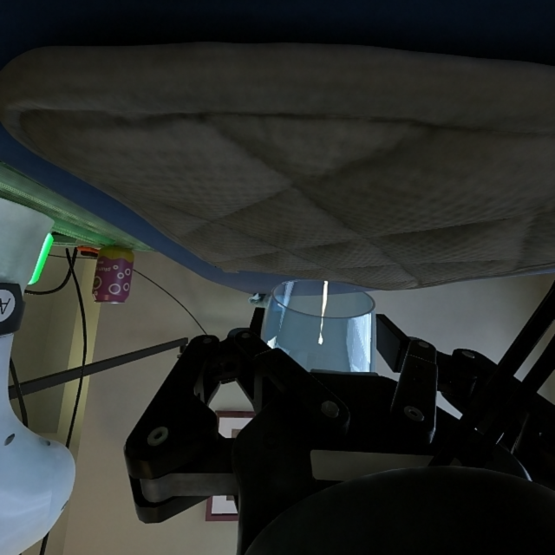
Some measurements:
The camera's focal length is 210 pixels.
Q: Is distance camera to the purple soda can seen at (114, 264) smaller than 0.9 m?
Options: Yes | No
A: Yes
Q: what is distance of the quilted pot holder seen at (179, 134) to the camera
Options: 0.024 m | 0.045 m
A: 0.045 m
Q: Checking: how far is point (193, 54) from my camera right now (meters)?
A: 0.032 m
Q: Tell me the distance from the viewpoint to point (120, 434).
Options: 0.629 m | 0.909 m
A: 0.909 m
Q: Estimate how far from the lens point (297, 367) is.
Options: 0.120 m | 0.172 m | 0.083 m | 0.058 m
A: 0.083 m
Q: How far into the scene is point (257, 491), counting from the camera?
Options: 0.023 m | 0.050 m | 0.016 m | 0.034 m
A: 0.050 m
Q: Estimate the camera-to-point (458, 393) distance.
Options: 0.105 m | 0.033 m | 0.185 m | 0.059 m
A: 0.105 m
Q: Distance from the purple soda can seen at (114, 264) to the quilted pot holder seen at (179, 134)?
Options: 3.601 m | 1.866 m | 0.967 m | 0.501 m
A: 0.501 m
